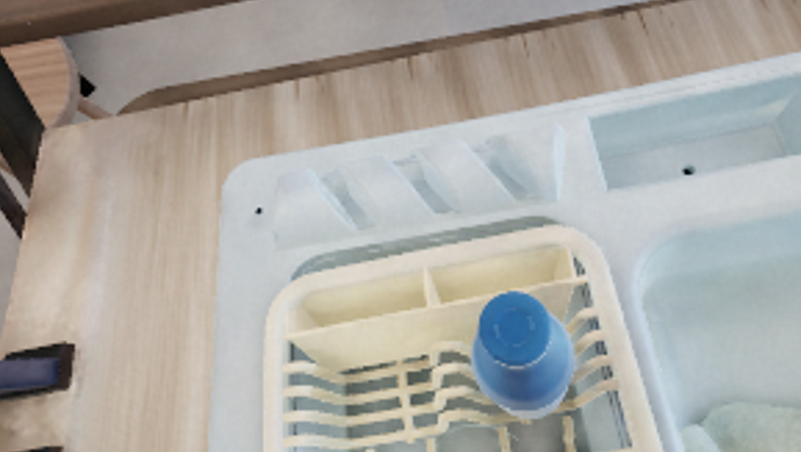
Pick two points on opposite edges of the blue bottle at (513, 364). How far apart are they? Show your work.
Real span: about 3.1 cm
Edges: (486, 396), (556, 316)
Apparent span = sqrt((556 - 486)^2 + (396 - 316)^2) = 106 px
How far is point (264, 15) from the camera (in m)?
1.349
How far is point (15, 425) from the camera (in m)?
0.294
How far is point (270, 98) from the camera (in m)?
0.365
